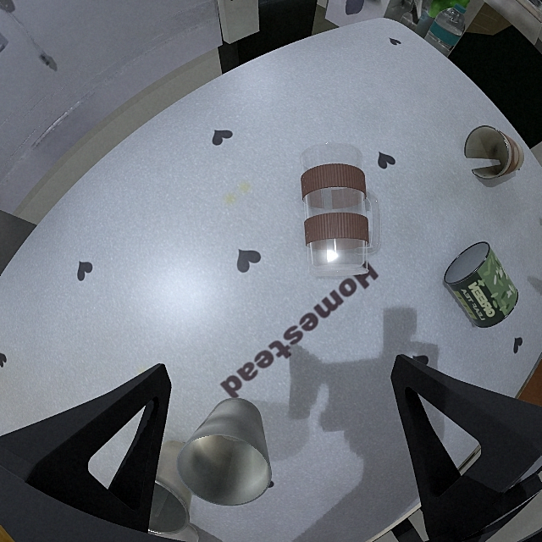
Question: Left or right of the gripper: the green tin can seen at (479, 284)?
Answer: Right.

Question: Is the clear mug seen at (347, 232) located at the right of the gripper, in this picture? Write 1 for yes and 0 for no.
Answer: 1

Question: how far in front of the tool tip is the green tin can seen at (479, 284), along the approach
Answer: 12.8 centimeters.

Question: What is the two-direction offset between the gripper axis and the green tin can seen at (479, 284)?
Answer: 22.5 centimeters to the right, 2.2 centimeters down.

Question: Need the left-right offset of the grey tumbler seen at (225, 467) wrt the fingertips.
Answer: 4.9 centimeters to the left.

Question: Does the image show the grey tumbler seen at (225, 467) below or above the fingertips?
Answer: Below.

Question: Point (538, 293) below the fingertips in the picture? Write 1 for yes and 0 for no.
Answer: 0.

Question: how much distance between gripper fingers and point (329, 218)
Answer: 16.9 centimeters.

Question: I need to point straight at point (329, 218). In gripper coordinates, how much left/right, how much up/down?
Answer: 5.0 centimeters to the right, 3.4 centimeters up.

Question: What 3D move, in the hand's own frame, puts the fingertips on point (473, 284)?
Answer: 21.9 centimeters to the right, 2.4 centimeters down, 13.2 centimeters forward.

